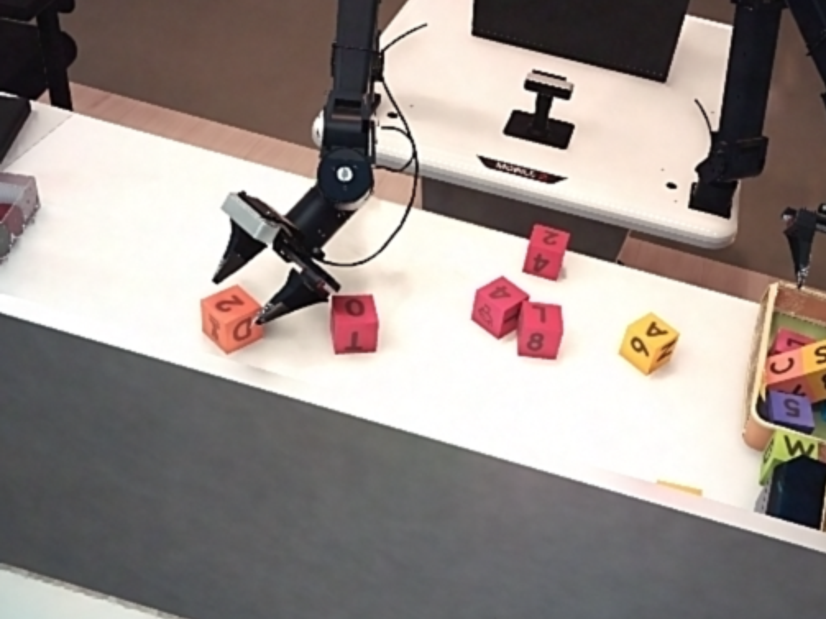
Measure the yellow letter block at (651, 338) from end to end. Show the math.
Physical size: about 6.8 cm
Edge pixels: (632, 365), (664, 322)
Apparent size = sqrt((664 - 632)^2 + (365 - 322)^2) = 54 px
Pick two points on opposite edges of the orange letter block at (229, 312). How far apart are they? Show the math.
Physical size: about 7.0 cm
Edge pixels: (219, 290), (245, 346)
Apparent size = sqrt((245 - 219)^2 + (346 - 290)^2) = 62 px
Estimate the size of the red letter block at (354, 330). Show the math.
Physical size: about 6.8 cm
Edge pixels: (353, 295), (356, 352)
Apparent size = sqrt((356 - 353)^2 + (352 - 295)^2) = 57 px
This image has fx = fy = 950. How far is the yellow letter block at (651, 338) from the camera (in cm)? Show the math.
Distance from the camera = focal length * physical size / apparent size = 950 * 6.8 / 54 = 119.6 cm
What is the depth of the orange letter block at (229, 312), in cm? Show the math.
Distance from the camera = focal length * physical size / apparent size = 950 * 7.0 / 62 = 107.3 cm
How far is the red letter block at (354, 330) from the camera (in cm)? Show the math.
Distance from the camera = focal length * physical size / apparent size = 950 * 6.8 / 57 = 113.3 cm
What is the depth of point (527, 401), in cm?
112.5
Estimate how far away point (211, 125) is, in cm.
275.9
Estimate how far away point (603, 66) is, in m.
1.781
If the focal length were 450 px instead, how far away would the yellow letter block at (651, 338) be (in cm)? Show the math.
Distance from the camera = focal length * physical size / apparent size = 450 * 6.8 / 54 = 56.7 cm
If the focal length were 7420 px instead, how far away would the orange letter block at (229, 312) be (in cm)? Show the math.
Distance from the camera = focal length * physical size / apparent size = 7420 * 7.0 / 62 = 837.7 cm
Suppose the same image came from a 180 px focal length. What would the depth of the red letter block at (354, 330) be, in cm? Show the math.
Distance from the camera = focal length * physical size / apparent size = 180 * 6.8 / 57 = 21.5 cm
